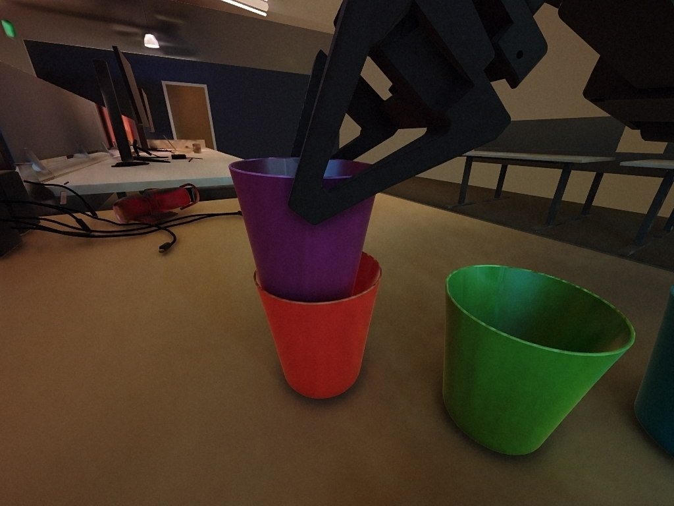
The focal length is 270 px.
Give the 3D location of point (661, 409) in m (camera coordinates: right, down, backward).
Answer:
(0.178, 0.086, -0.147)

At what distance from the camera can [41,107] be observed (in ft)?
3.60

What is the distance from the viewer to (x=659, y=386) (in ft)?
0.48

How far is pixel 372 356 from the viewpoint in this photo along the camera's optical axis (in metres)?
0.21

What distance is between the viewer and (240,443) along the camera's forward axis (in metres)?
0.15

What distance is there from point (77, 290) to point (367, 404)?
0.34 m

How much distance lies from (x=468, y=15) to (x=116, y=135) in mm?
2018

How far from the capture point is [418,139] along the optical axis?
0.341 ft

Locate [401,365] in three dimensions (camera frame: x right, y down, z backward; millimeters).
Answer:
(50, 86, -205)

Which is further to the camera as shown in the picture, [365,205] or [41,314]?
[41,314]

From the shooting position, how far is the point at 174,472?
13.8 cm

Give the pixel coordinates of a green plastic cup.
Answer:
(562, 332)

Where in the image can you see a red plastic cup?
(320, 347)

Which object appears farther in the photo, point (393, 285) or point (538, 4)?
point (393, 285)

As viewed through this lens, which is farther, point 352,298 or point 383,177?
point 352,298

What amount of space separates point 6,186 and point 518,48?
704 mm

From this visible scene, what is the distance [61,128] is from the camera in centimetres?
125.9

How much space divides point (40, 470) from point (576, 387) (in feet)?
0.86

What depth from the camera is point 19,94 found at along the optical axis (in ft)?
3.12
